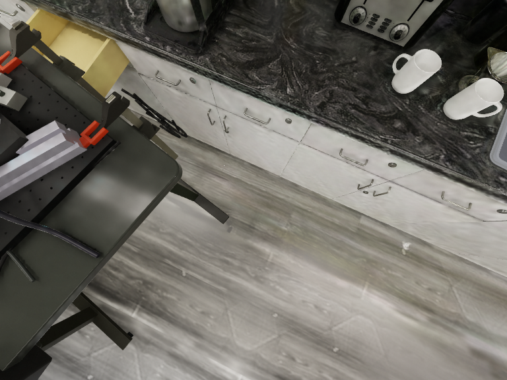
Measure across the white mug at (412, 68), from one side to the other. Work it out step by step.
Actual size ≈ 10.3 cm
Edge pixels: (401, 54), (423, 81)
Apparent size = √((423 - 401)² + (81 - 54)²) = 35 px
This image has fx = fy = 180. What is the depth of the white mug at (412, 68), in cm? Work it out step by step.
Distance = focal length × actual size / apparent size = 180 × 10.3 / 35 = 53.0 cm
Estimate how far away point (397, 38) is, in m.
0.583
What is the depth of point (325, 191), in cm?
120.7
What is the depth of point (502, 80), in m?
0.513
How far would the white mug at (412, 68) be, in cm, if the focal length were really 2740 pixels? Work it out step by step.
Distance = focal length × actual size / apparent size = 2740 × 10.3 / 35 = 806.3 cm
